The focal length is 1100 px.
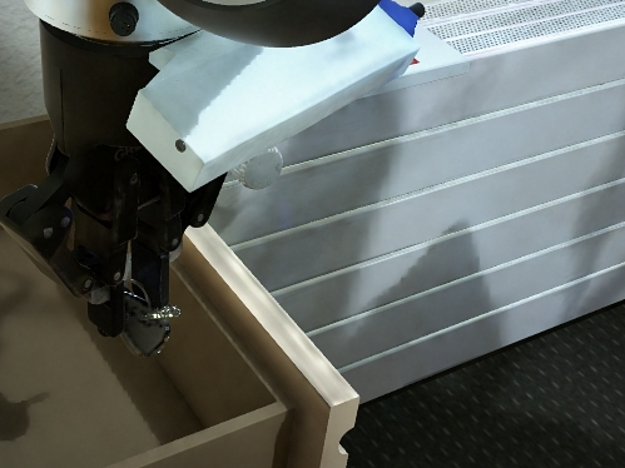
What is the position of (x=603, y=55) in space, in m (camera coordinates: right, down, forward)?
(0.305, -0.188, 1.159)

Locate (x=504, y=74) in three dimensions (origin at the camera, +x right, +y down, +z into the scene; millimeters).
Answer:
(189, -158, 1086)

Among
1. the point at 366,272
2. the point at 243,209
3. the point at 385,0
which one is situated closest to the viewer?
the point at 385,0

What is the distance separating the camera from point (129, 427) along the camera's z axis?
693 mm

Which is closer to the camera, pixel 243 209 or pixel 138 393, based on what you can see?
pixel 138 393

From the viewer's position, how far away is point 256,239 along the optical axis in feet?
3.370

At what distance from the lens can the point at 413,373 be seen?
4.270ft

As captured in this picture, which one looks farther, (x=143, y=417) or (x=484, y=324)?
(x=484, y=324)

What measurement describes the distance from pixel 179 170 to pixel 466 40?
0.735 metres

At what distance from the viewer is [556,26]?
1.125 meters

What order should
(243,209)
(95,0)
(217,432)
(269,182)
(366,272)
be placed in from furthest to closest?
(366,272), (243,209), (269,182), (217,432), (95,0)

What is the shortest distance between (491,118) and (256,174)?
0.318m

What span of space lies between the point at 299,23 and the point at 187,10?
32 millimetres

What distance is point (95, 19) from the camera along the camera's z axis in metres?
0.417

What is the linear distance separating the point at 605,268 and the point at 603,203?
12.4 centimetres

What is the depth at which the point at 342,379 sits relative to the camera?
0.589 m

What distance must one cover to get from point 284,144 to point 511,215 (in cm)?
36.7

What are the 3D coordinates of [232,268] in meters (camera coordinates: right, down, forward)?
(-0.048, 0.020, 0.653)

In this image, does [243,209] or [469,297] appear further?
[469,297]

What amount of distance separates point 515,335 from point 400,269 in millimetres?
281

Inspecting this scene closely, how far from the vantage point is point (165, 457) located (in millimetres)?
561

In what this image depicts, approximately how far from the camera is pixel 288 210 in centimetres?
102.3

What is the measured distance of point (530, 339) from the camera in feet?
5.430
